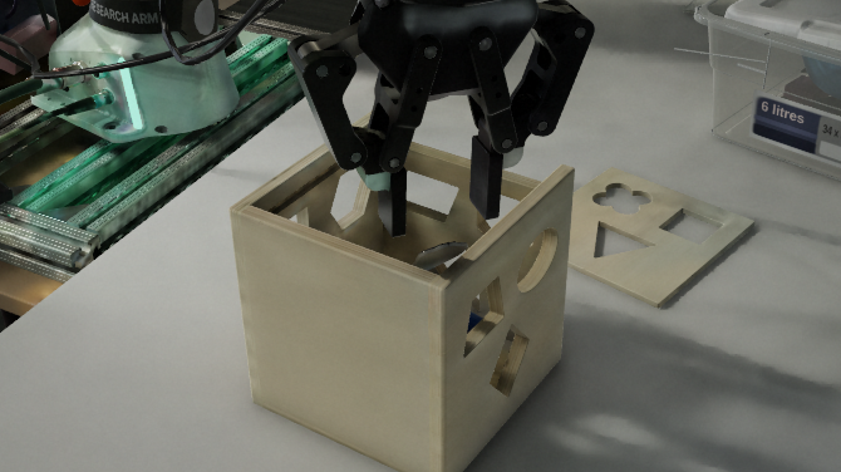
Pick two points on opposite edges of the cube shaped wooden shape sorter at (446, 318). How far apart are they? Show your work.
Real size: about 19.8 cm
Edge pixels: (240, 302), (563, 327)
Size in the image = sqrt((563 - 240)^2 + (327 - 302)^2) = 324 px
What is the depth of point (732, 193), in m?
0.891
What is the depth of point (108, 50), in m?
1.124
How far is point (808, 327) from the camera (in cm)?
75.3
